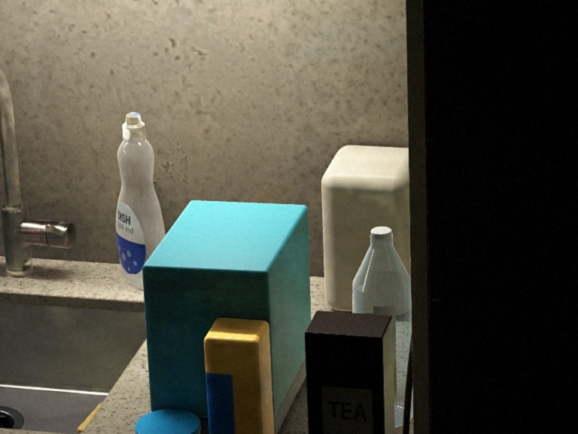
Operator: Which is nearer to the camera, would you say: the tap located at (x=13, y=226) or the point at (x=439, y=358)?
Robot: The point at (x=439, y=358).
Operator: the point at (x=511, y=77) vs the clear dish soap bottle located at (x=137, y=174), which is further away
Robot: The clear dish soap bottle located at (x=137, y=174).
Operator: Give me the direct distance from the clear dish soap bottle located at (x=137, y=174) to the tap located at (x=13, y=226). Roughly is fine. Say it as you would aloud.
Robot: Twenty-two centimetres.
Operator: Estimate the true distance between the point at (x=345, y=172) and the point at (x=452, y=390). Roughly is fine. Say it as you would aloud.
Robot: Sixty-six centimetres.
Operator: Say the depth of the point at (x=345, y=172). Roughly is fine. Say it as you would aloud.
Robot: Two hundred ninety-nine centimetres.
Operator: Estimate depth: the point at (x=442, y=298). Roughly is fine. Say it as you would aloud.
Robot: Two hundred thirty-six centimetres.
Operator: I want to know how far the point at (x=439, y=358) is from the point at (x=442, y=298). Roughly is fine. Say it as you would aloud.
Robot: Seven centimetres.
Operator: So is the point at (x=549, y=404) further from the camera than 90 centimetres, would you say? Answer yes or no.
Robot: Yes.
